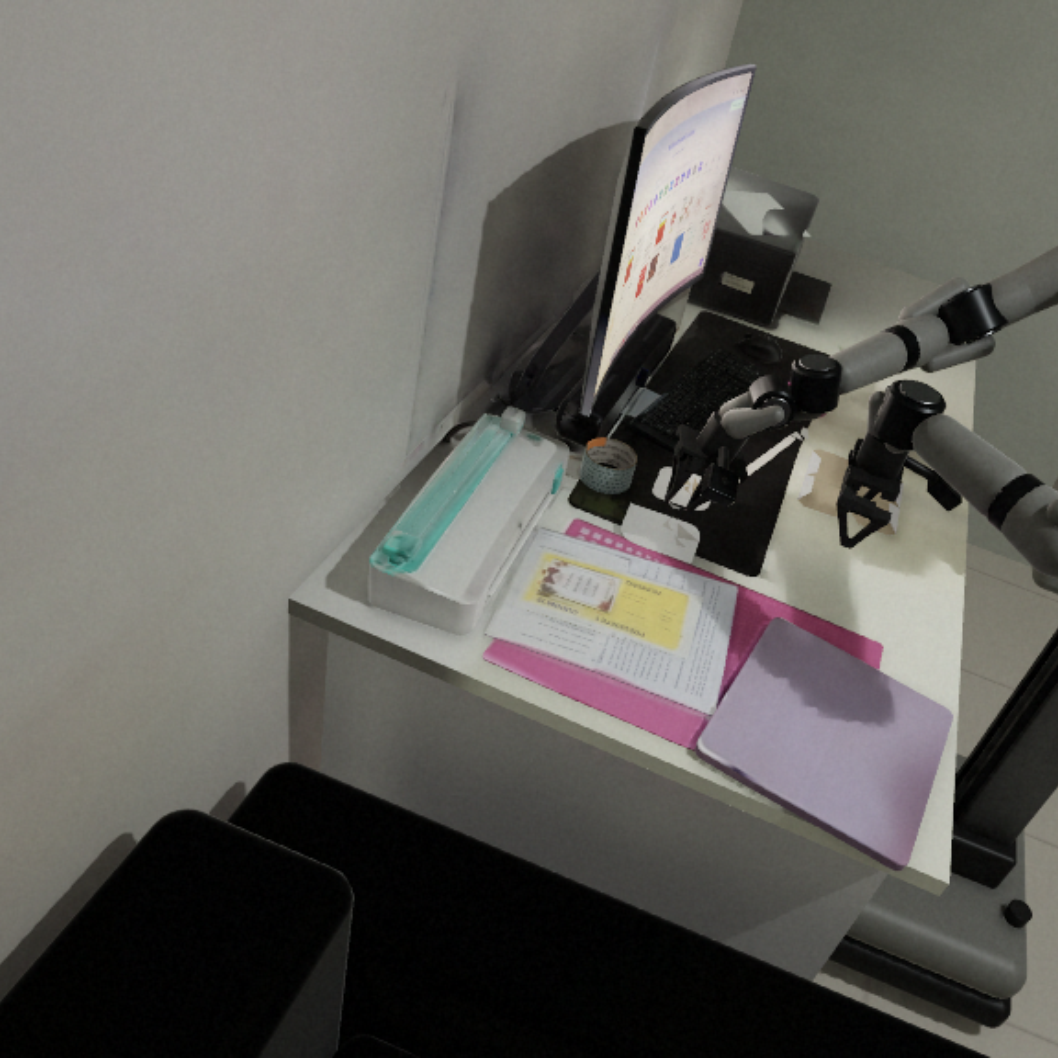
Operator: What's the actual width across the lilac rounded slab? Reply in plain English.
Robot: From the image, the width of the lilac rounded slab is estimated at 25 cm.
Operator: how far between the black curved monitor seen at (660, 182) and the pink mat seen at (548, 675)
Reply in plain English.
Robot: The black curved monitor seen at (660, 182) and the pink mat seen at (548, 675) are 69 cm apart.
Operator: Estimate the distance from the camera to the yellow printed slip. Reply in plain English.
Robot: The distance between the lens and the yellow printed slip is 123 cm.
